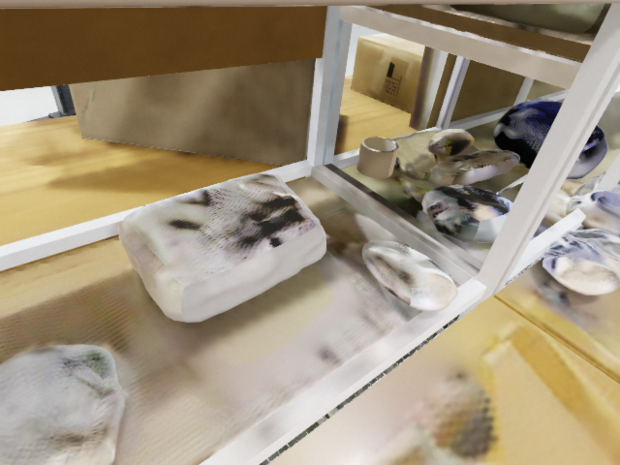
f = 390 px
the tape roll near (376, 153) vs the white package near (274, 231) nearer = white package
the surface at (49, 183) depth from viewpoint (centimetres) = 73.8
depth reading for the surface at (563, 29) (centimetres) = 46.5
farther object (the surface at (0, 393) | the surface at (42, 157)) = surface at (42, 157)
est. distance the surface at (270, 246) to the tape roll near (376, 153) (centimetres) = 40.1
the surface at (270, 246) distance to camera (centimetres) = 53.3
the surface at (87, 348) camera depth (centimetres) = 45.9
